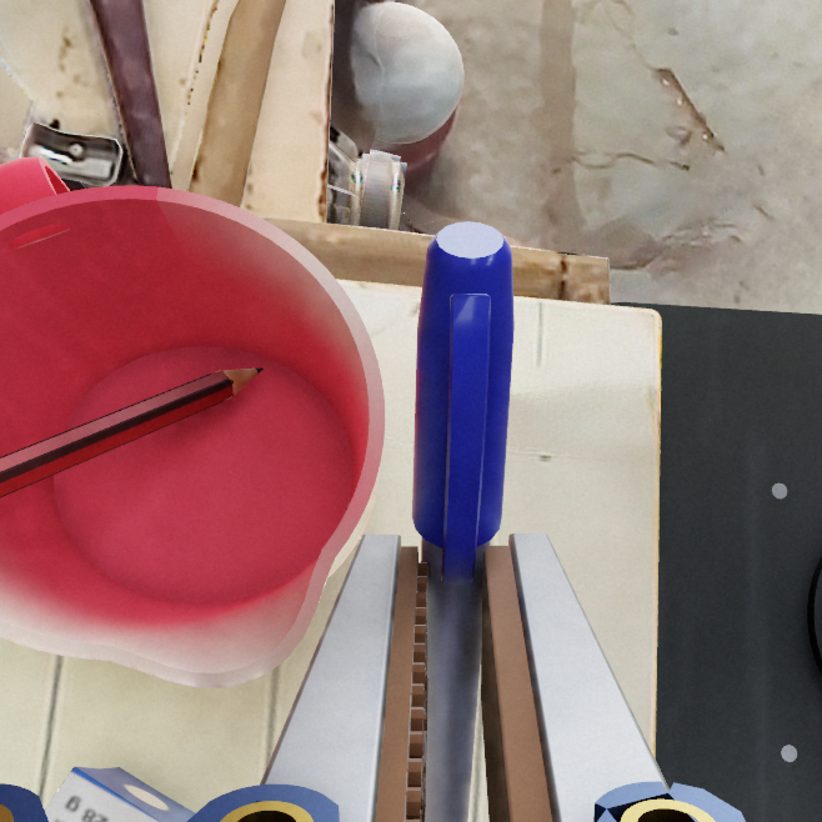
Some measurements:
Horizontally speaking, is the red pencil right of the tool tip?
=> no
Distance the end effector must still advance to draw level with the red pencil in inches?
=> 4.1 inches
